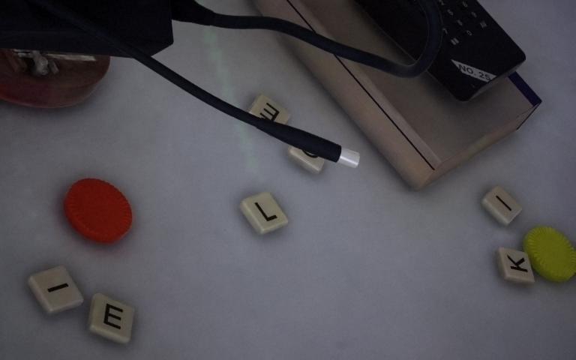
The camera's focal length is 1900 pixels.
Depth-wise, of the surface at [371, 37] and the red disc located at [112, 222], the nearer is the red disc located at [112, 222].
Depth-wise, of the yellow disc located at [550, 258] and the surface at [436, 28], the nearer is the surface at [436, 28].
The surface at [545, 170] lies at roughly 106 cm from the camera.
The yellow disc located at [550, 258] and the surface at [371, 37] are 15 cm apart.
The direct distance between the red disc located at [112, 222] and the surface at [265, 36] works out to 19 cm.
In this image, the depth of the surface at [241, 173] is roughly 93 cm.
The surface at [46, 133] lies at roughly 88 cm from the camera.
